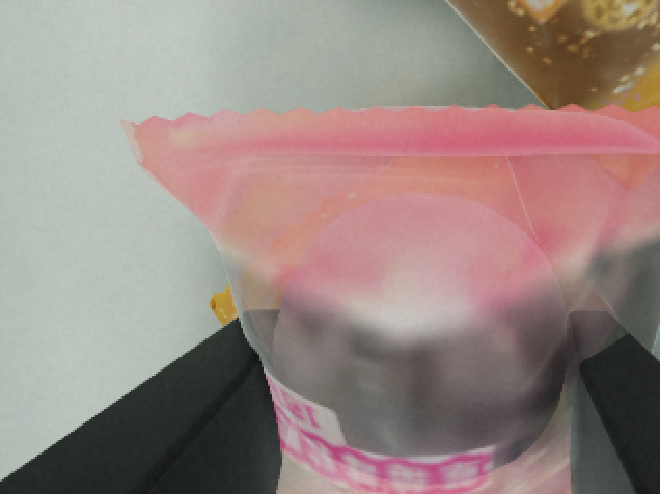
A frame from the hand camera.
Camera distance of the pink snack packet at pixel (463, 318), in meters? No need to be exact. Approximately 0.07 metres
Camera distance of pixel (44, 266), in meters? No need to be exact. Approximately 0.16 metres
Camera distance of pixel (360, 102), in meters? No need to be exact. Approximately 0.14 metres
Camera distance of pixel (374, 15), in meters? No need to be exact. Approximately 0.13 metres
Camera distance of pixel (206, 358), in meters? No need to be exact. Approximately 0.08 metres
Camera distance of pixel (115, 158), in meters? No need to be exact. Approximately 0.15 metres
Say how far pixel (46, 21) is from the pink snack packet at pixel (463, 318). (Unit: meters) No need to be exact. Approximately 0.10 metres
